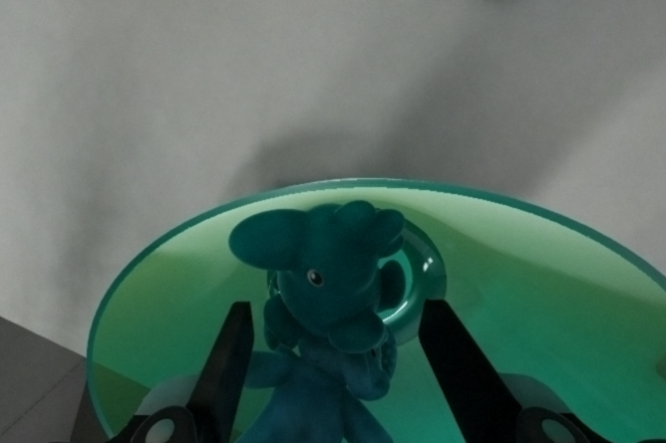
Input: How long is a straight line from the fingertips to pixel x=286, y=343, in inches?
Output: 2 in, roughly.
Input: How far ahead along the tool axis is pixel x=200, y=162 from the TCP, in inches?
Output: 2 in forward.
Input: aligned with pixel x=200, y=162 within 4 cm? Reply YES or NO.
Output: NO
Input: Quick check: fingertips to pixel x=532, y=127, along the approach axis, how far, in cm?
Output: Approx. 3 cm.
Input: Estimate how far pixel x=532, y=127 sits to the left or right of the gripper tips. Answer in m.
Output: It comes to 0.08 m to the right.
